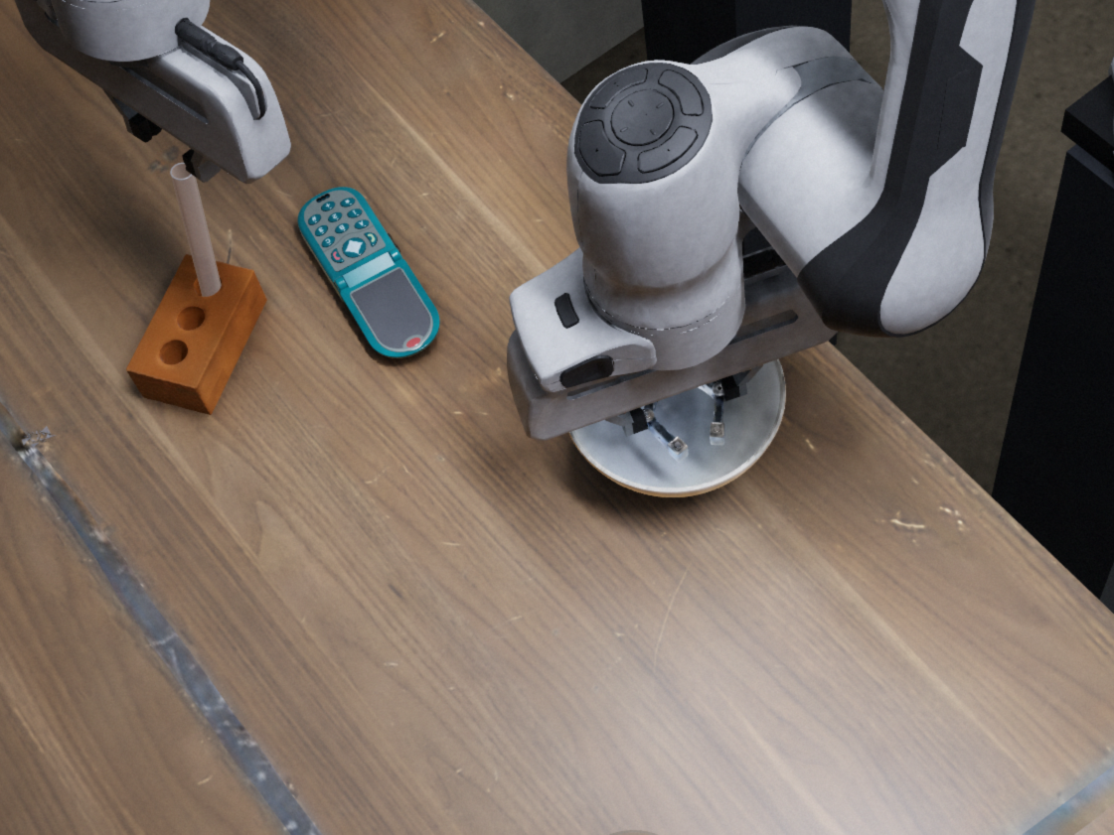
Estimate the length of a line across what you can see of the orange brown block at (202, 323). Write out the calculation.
Real span ≈ 10.7 cm
Edges: (163, 402), (232, 265)
Apparent span = sqrt((232 - 163)^2 + (402 - 265)^2) = 153 px
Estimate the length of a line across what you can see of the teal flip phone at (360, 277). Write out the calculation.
Real span ≈ 5.2 cm
Edges: (336, 293), (400, 253)
Apparent span = sqrt((400 - 336)^2 + (293 - 253)^2) = 75 px
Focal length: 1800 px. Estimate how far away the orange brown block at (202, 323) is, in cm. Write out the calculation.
Depth = focal length * real span / apparent span = 1800 * 10.7 / 153 = 125.9 cm
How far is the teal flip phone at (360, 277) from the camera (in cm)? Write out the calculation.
Depth = focal length * real span / apparent span = 1800 * 5.2 / 75 = 124.8 cm
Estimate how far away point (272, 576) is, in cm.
117.3
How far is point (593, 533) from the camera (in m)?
1.162
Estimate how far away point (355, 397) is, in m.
1.235
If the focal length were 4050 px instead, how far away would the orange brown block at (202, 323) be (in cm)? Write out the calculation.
Depth = focal length * real span / apparent span = 4050 * 10.7 / 153 = 283.2 cm
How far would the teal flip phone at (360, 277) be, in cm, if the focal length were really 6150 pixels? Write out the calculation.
Depth = focal length * real span / apparent span = 6150 * 5.2 / 75 = 426.4 cm
